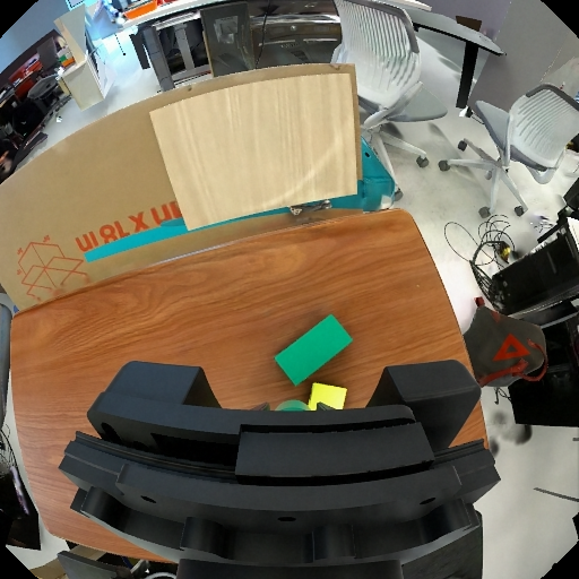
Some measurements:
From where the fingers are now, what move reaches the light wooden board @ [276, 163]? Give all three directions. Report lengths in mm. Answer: left by 17, up by 143, forward by 199
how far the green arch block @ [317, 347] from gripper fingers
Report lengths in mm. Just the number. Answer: 66
